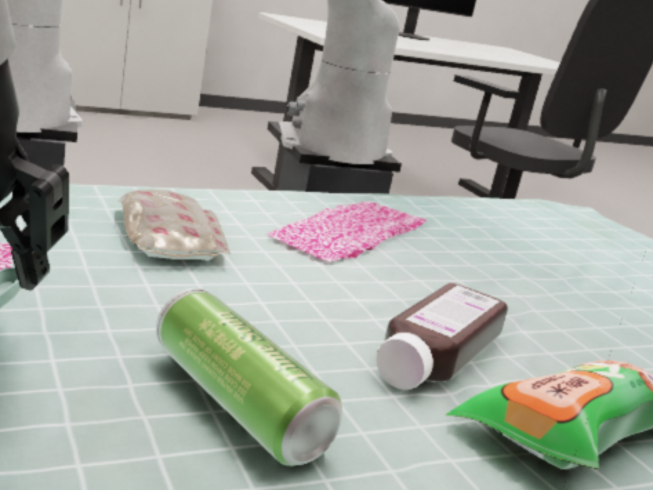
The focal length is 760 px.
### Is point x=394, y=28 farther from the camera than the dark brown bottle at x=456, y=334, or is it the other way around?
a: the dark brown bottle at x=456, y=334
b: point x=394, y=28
b

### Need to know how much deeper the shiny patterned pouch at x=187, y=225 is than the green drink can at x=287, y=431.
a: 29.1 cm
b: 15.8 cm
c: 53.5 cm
a

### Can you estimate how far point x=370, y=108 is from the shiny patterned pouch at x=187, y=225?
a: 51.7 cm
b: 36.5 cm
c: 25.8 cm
a

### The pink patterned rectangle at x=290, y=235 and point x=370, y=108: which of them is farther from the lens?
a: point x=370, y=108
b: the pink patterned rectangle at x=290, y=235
a

